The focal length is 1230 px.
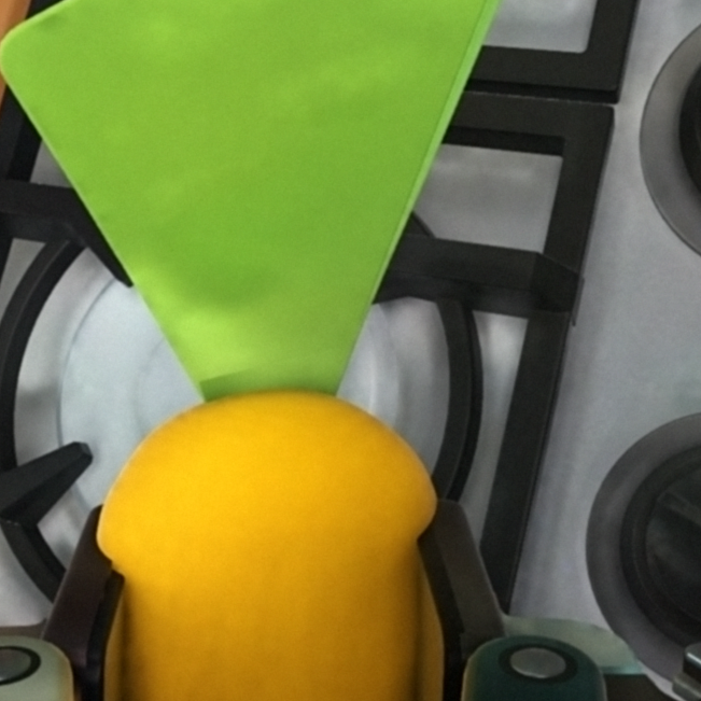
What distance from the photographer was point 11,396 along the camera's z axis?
27.0 centimetres

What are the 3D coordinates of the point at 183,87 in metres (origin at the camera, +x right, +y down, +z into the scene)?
(-0.016, -0.026, 0.120)

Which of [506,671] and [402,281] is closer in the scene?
[506,671]

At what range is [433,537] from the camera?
0.445 ft

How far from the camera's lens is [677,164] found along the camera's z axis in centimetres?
23.8

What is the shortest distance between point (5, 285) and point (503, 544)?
13.0 cm

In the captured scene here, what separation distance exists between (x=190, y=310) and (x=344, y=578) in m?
0.033

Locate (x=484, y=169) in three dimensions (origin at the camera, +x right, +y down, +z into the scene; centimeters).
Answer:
(2.7, -3.7, 25.2)

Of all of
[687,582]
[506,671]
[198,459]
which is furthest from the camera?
[687,582]

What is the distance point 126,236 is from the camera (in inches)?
4.99

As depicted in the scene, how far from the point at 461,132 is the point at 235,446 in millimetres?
137

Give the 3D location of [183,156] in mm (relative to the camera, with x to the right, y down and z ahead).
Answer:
(-17, -20, 124)

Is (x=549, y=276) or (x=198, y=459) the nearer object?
(x=198, y=459)

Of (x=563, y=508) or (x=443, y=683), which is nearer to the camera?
(x=443, y=683)

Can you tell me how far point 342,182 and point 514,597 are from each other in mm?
119

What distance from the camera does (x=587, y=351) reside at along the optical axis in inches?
9.33

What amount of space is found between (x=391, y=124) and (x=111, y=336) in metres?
0.147

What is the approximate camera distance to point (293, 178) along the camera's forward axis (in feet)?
0.422

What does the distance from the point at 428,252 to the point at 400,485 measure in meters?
0.104

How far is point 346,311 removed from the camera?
13.9 centimetres

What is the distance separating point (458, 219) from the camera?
25.1 cm

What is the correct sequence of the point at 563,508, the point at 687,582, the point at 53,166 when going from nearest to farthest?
1. the point at 687,582
2. the point at 563,508
3. the point at 53,166

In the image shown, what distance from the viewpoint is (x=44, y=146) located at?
285 millimetres
